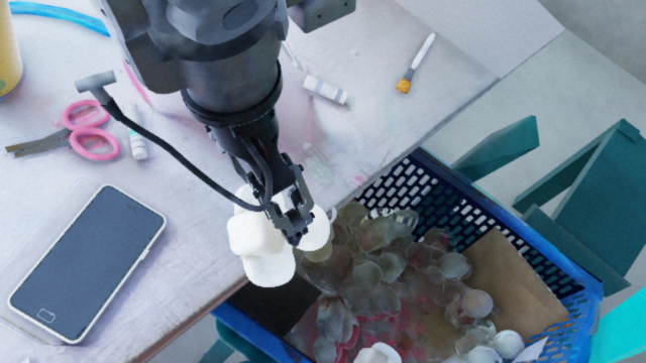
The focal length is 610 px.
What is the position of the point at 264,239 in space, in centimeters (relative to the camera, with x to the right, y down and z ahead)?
(-5.0, 5.0, 52.7)

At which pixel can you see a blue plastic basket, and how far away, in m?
[512,285], 0.998 m

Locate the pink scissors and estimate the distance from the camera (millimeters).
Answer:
(50, 143), 664 millimeters

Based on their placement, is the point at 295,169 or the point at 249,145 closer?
the point at 249,145

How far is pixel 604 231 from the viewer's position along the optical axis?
1250 millimetres

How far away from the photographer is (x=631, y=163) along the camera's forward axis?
4.463 feet

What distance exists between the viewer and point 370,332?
3.316 feet

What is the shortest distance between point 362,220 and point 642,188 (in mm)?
713

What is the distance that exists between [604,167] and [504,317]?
1.634 feet

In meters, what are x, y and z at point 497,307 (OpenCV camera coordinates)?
(0.295, 0.213, 1.036)

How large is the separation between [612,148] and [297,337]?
0.854 m

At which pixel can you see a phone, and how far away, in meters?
(117, 234), 0.634 meters

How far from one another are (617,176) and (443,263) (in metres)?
0.560

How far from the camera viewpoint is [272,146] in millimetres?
453

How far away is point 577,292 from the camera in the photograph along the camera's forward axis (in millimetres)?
999

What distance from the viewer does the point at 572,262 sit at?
3.158ft

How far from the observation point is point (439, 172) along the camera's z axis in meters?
0.977

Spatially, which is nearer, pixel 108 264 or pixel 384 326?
pixel 108 264

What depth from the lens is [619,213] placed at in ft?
4.213

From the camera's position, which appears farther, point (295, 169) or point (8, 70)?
point (8, 70)
